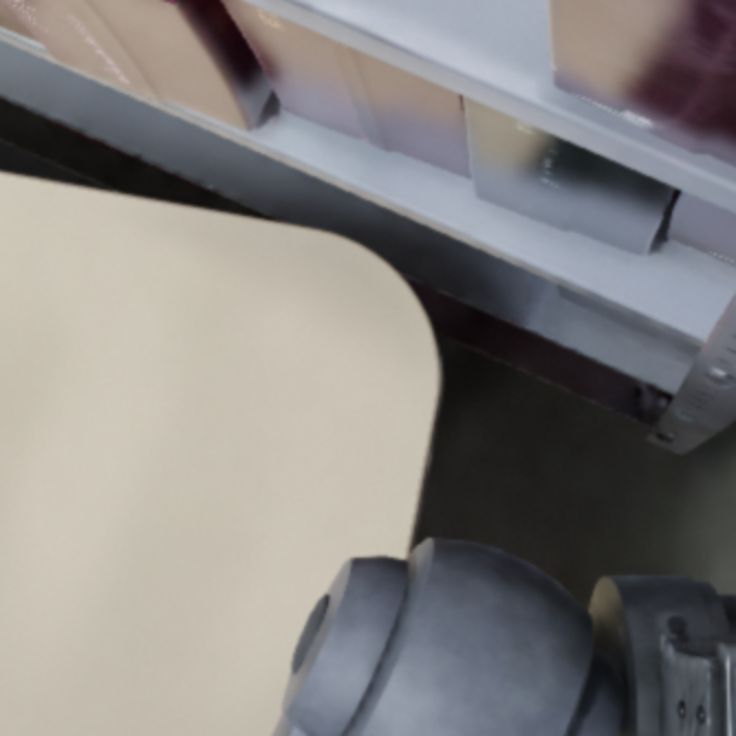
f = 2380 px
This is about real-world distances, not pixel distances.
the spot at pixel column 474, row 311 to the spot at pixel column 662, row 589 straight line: 823 mm
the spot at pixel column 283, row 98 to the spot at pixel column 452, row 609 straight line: 207 mm
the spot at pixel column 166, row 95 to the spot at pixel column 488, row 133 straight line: 194 mm
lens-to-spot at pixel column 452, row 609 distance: 715 mm
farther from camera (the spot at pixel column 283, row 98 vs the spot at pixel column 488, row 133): The spot at pixel column 283, row 98
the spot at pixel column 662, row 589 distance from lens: 746 mm
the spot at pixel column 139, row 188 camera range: 1589 mm
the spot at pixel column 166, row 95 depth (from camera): 849 mm
